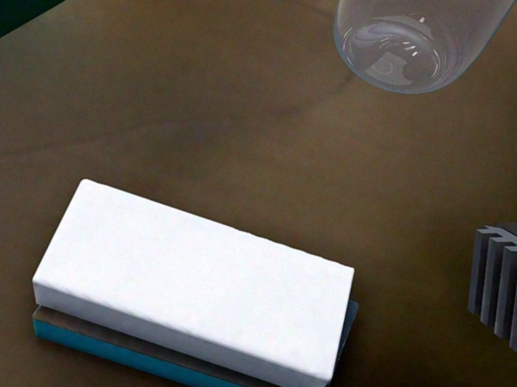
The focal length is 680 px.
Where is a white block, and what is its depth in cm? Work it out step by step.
Pixel: (266, 322)
Edge pixels: (52, 238), (341, 335)
Apparent size = sqrt((341 - 52)^2 + (335 - 238)^2) = 305 px
True size ≈ 10.4 cm
Distance from the camera = focal length * true size / apparent size = 680 * 10.4 / 305 = 23.2 cm
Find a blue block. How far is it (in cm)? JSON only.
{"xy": [71, 334], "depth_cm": 24.3}
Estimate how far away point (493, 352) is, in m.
0.270
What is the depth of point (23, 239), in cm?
27.7
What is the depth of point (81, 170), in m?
0.298
